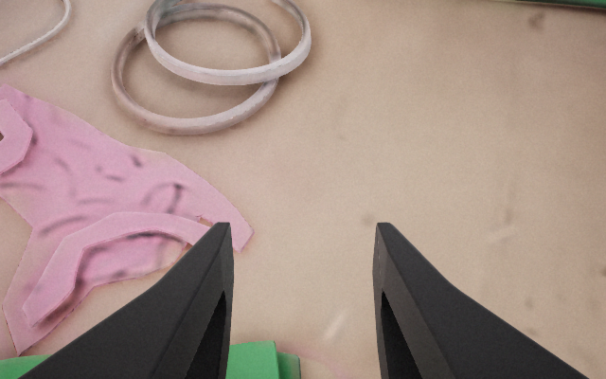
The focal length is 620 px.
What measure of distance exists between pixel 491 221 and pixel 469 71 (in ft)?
0.286

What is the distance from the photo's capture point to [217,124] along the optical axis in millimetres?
286

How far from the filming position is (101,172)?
0.908 feet

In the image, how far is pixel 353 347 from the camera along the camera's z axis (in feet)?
0.752

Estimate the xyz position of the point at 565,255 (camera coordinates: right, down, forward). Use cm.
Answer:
(10.5, 2.6, 24.8)

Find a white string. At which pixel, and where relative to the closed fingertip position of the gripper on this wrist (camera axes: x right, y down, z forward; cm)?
(26, 48), offset (-14.4, -8.5, 18.9)

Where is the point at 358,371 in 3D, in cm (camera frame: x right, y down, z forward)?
(2.0, 6.6, 22.4)

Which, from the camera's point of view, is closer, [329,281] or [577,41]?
[329,281]

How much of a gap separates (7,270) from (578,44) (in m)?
0.289

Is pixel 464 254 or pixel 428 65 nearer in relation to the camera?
pixel 464 254

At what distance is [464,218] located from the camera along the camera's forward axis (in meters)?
0.259

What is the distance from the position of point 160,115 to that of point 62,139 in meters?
0.046

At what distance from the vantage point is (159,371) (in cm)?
7.5

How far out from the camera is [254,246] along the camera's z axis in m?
0.255

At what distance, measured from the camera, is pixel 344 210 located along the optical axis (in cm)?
26.3

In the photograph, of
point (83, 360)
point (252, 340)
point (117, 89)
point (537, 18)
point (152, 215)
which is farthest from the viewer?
point (537, 18)

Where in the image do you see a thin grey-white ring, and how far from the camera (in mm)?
[219, 80], 293 mm

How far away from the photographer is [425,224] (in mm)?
258

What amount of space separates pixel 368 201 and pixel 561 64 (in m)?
0.128
